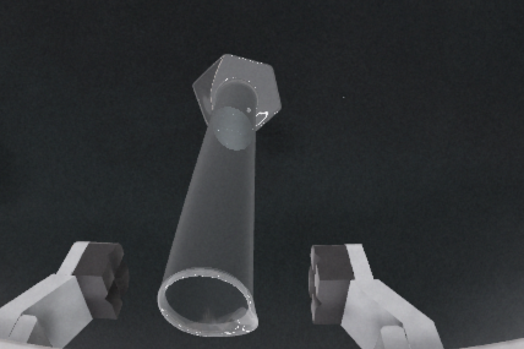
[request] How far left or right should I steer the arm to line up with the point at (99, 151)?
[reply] left 4.5 inches
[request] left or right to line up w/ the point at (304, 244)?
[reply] right
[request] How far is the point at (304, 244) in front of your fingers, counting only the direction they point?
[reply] 7.1 inches
